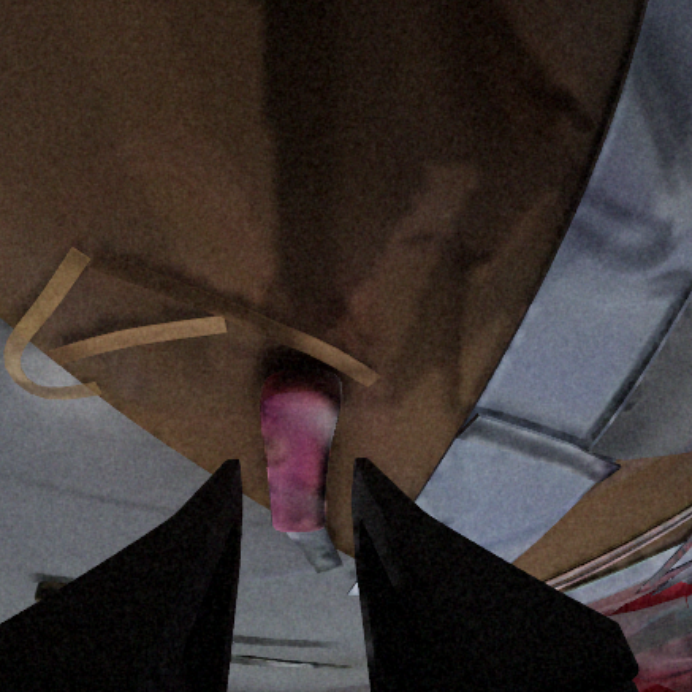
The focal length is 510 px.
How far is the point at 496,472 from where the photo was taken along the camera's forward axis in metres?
0.15

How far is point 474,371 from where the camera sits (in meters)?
0.12

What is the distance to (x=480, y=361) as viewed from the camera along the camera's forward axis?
11.9 cm

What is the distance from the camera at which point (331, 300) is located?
103mm

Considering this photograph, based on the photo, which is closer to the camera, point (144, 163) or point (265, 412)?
point (144, 163)

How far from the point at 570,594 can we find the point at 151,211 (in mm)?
314

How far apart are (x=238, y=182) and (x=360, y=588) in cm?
8.7

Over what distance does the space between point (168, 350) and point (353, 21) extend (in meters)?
0.08

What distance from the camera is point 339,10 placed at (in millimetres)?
65

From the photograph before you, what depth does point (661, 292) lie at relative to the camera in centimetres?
10.8

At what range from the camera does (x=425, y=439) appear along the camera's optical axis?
13.8 centimetres

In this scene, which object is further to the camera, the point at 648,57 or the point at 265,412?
the point at 265,412

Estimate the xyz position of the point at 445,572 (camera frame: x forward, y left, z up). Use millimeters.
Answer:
(63, -14, -30)

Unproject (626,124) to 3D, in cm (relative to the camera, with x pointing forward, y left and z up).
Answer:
(7.8, -5.3, 3.9)

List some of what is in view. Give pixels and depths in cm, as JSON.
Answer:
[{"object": "pink utility knife", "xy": [295, 477], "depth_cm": 13.2}, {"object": "curled tan strips", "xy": [72, 269], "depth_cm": 8.9}, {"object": "long thin strip", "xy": [653, 529], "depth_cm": 21.8}]

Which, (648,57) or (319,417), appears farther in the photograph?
(319,417)

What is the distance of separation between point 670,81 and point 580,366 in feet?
0.24

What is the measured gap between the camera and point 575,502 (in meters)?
0.18
